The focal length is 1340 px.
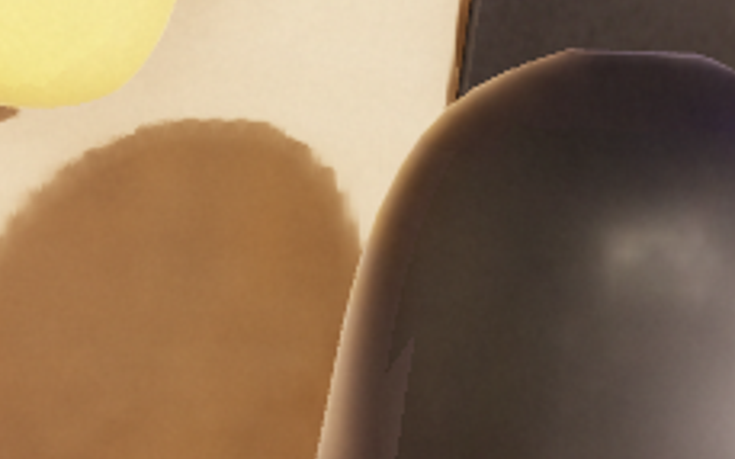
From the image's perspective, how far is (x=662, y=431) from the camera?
0.405 ft

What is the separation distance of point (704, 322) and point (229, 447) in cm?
12.5

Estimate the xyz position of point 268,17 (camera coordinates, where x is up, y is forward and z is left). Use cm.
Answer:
(3.4, 21.8, 1.6)

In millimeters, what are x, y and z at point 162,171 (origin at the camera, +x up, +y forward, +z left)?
(9, 223, 34)

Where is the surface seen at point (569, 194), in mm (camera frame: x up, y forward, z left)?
(3, 130, -20)

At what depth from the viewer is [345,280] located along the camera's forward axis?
227 mm

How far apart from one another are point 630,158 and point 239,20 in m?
0.102

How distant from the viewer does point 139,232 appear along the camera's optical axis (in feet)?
0.739

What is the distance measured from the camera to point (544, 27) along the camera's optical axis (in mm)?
215

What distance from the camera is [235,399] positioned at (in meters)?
0.231

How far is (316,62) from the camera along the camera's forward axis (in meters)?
0.219

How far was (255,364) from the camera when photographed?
23.0cm

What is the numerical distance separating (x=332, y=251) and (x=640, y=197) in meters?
0.103

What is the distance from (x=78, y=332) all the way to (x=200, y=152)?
3.8 centimetres

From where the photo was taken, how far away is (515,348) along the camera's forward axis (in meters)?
0.126

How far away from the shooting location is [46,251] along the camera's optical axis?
0.741 feet
